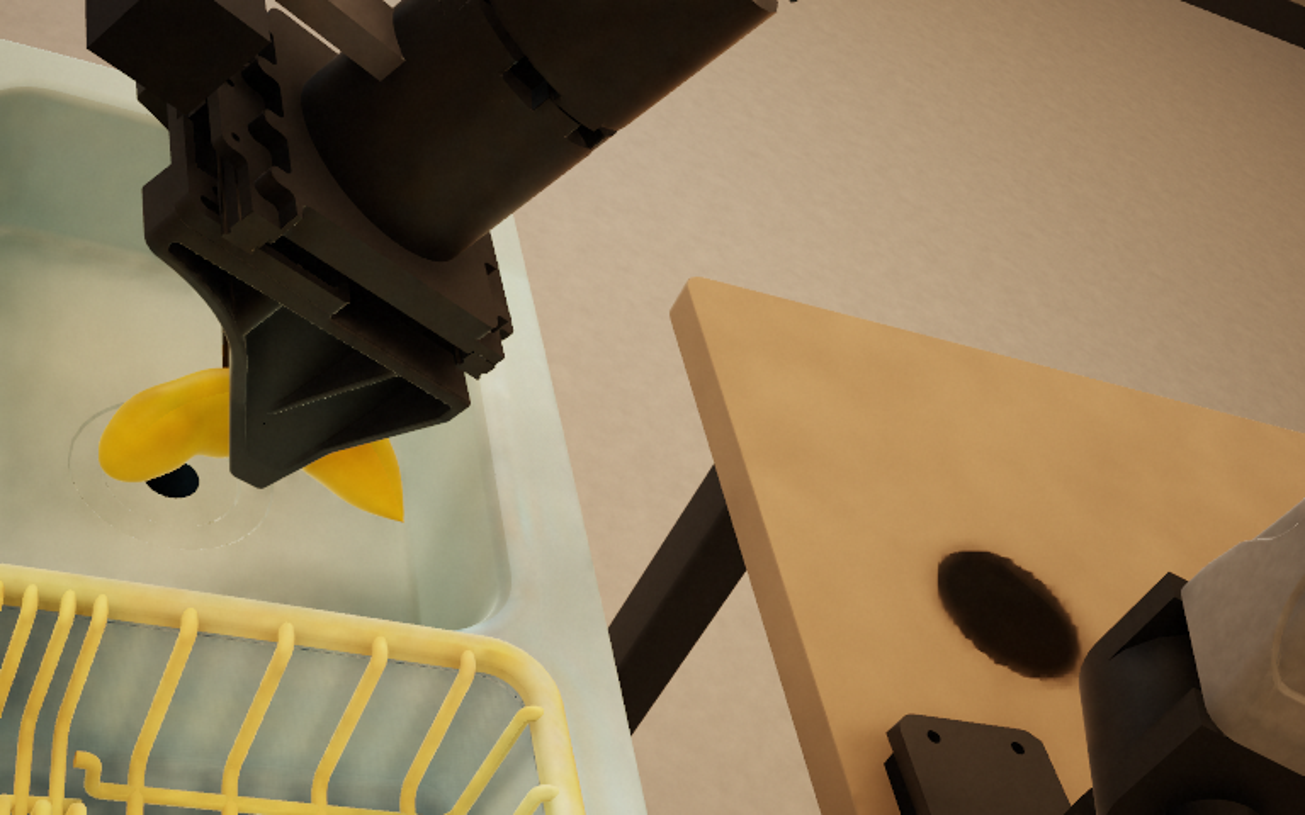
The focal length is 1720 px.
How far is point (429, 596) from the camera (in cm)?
54.0
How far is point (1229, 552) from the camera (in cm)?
51.7
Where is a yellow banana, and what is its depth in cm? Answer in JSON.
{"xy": [158, 425], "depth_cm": 46.6}
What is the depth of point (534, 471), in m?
0.53
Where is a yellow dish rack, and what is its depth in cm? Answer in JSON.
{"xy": [146, 607], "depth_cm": 41.8}
